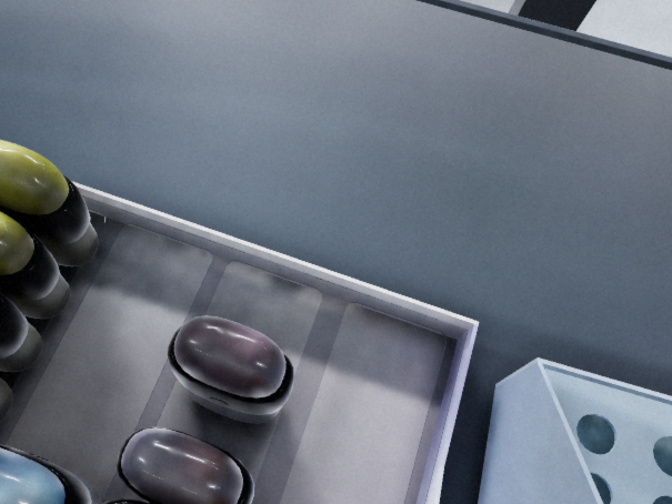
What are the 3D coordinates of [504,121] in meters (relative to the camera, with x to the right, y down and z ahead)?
(0.073, -0.057, 0.274)

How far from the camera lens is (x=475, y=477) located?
20.4cm

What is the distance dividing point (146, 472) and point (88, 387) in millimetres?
72

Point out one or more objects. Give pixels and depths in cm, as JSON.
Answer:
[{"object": "dark purple oval capsule", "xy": [190, 471], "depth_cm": 13.7}]

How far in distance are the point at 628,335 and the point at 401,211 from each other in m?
0.096

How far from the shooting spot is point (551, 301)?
0.237 metres

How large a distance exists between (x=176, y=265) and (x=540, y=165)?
158 mm

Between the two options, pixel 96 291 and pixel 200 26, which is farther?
pixel 200 26

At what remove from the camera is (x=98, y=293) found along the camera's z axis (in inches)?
8.32

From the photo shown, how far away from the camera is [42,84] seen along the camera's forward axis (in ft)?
0.827

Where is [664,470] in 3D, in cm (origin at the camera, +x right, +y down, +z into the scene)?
(10.4, 7.0, 19.9)

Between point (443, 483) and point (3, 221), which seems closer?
point (3, 221)

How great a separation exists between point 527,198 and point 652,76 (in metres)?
0.097

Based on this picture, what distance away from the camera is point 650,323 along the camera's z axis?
23.9 centimetres

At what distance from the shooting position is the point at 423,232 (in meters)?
0.244

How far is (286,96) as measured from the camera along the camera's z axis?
266 millimetres

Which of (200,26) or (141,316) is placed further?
(200,26)

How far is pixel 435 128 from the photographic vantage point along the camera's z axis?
26.8cm
